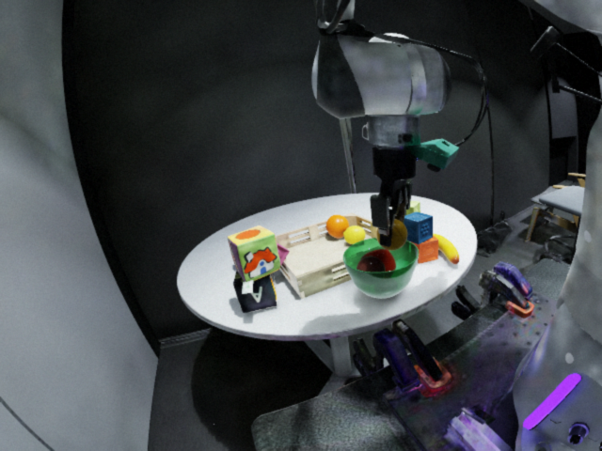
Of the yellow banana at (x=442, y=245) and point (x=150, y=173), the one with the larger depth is point (x=150, y=173).
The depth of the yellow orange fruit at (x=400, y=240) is 45.5 centimetres.
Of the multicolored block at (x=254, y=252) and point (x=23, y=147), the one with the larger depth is point (x=23, y=147).
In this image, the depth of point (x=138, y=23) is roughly 98.3 centimetres.
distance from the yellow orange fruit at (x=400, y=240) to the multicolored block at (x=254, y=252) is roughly 26.4 centimetres
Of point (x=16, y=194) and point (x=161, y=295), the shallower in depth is point (x=16, y=194).
